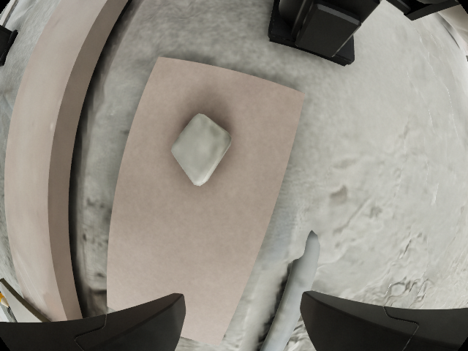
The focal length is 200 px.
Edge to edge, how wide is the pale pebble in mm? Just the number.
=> 24
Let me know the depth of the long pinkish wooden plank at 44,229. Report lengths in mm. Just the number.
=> 84
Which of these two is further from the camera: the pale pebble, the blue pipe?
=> blue pipe
